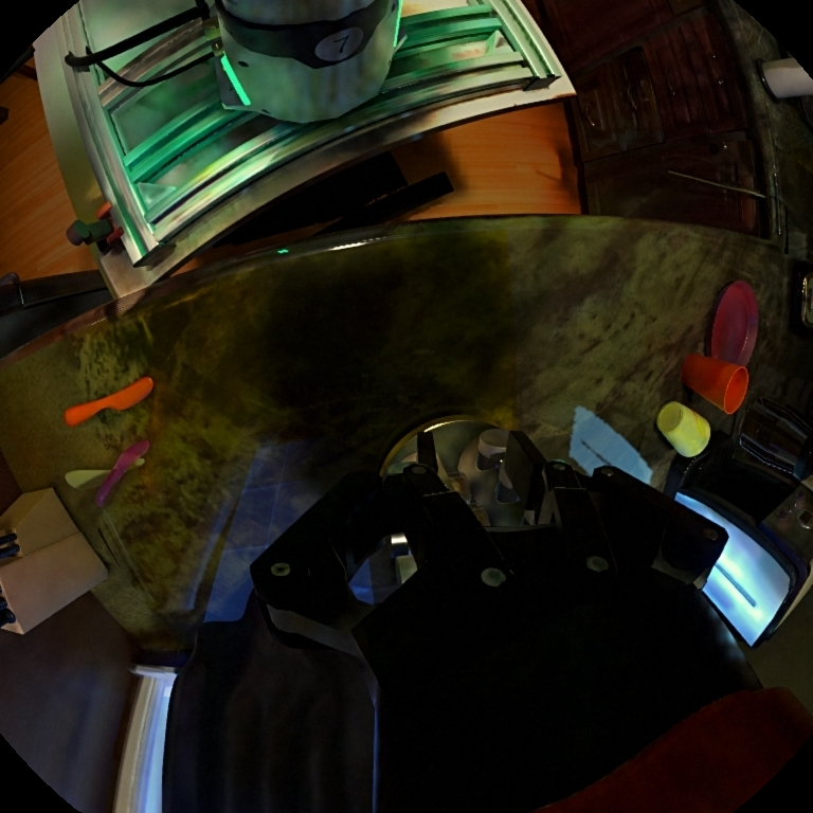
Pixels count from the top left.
To center on the orange knife near x=146, y=384, the arm must translate left.
The gripper is lined up with the point at x=554, y=326 once it moves 5.9 inches to the right and 1.6 inches up.
Straight-line range from the fingertips to the point at x=393, y=392: 9.2 inches.
The orange knife near x=146, y=384 lies ahead of the gripper tips, along the gripper axis, by 6.8 inches.
